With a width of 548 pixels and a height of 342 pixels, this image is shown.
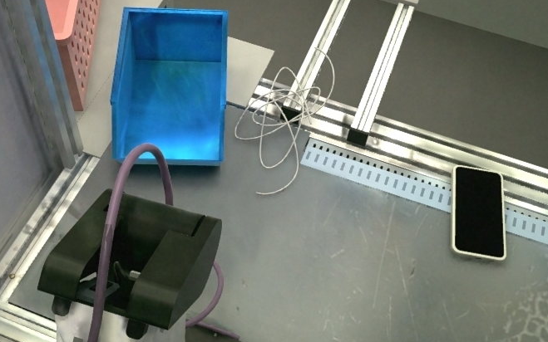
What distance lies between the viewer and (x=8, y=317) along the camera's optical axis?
875 mm

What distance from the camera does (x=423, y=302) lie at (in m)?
0.922

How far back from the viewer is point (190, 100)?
3.581 feet

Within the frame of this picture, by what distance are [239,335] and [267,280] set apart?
87mm

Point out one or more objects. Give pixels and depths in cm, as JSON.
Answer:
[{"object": "phone", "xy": [474, 227], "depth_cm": 98.4}, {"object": "blue bin", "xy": [150, 100], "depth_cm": 108.6}]

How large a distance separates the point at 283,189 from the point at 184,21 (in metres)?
0.312

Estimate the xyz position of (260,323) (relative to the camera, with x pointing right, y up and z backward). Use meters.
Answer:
(-0.018, -0.201, -0.887)

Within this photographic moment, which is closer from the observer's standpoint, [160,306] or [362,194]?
[160,306]

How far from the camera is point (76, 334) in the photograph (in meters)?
0.437

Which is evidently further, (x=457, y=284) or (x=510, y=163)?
(x=510, y=163)

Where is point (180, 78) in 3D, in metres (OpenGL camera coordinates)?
(-0.156, 0.154, -1.116)

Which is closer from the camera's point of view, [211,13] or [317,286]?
[317,286]

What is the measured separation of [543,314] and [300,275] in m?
0.334

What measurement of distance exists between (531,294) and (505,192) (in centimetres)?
17.5

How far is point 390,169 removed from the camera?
3.465ft

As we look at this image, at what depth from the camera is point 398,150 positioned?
107.6 cm

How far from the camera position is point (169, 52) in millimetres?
1121

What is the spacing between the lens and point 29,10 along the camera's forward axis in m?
0.764
